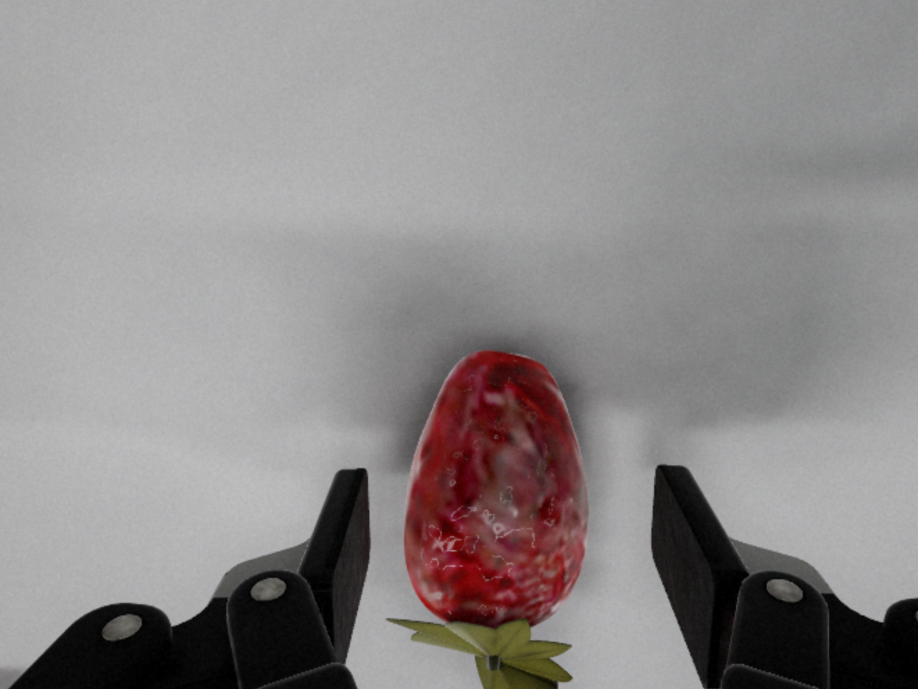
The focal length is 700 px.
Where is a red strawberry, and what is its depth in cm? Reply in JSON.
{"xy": [499, 553], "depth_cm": 14.2}
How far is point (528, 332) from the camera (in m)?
0.16
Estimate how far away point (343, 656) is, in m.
0.12
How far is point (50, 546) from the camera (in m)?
0.17
